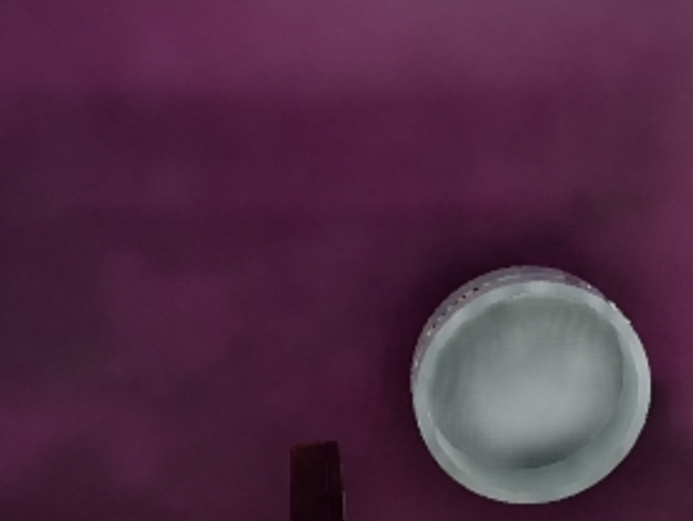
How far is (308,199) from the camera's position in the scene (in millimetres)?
201

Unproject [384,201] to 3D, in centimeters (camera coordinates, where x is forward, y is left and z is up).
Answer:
(20.2, -0.6, 1.0)

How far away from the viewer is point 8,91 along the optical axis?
19.6cm

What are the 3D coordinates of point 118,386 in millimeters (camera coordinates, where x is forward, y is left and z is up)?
(208, 40, -22)

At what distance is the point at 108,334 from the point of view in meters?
0.206

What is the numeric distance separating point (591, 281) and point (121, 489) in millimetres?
91

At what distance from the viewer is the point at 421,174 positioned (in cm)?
20.1

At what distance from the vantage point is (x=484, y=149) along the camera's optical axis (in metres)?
0.200

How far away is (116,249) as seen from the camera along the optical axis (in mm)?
202

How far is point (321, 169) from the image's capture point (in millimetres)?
200

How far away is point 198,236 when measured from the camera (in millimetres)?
202

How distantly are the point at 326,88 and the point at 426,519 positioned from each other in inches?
3.12

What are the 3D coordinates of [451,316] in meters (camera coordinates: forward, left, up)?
(0.194, -0.017, -0.009)

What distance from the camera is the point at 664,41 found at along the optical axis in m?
0.197
